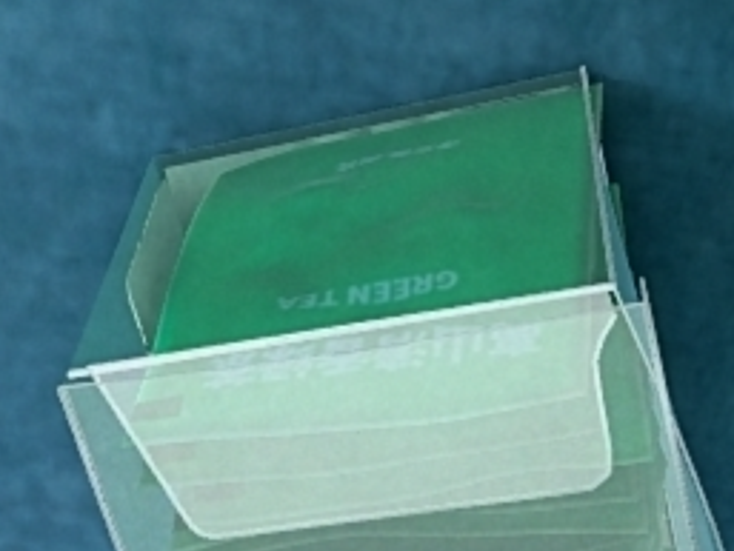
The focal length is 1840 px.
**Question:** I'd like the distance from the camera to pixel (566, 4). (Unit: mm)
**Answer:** Around 382mm.

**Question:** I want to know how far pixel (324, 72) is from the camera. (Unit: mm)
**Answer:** Around 391mm.

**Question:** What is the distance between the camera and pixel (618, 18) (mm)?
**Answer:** Around 383mm.

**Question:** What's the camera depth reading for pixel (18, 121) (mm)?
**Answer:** Around 399mm.

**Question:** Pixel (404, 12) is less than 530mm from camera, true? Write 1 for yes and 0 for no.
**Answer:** 1

